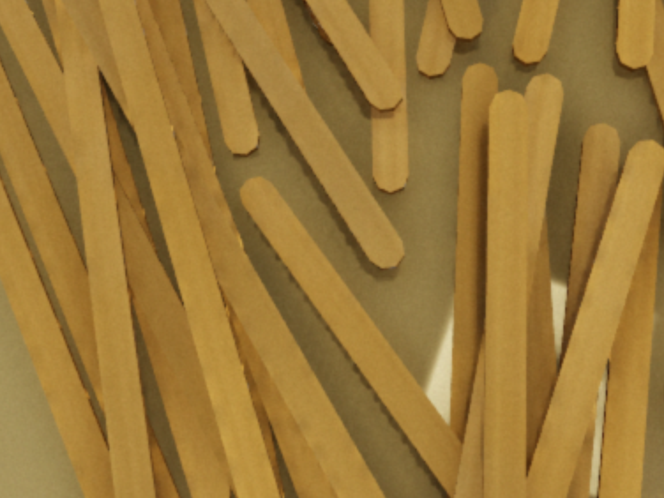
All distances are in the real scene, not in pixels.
the spot at pixel (301, 131) / the spot at pixel (66, 147) distance	0.04 m
depth of the spot at pixel (631, 316)	0.14 m
more remote of the spot at pixel (299, 27) and the spot at pixel (486, 377)	the spot at pixel (299, 27)
viewer distance to the spot at pixel (66, 147)	0.15 m
the spot at pixel (301, 131) z distance from camera	0.15 m
distance from camera to the spot at pixel (0, 472)	0.14 m
